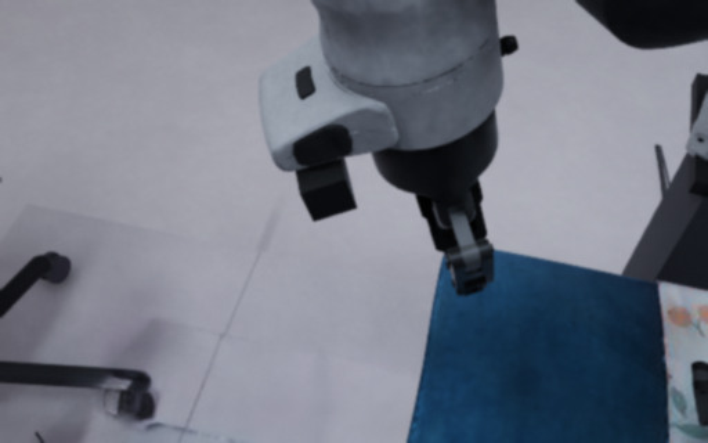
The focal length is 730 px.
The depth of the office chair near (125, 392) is 1380 mm.
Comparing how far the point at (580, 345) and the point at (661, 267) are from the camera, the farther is the point at (661, 267).
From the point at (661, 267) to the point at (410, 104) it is 694 mm.
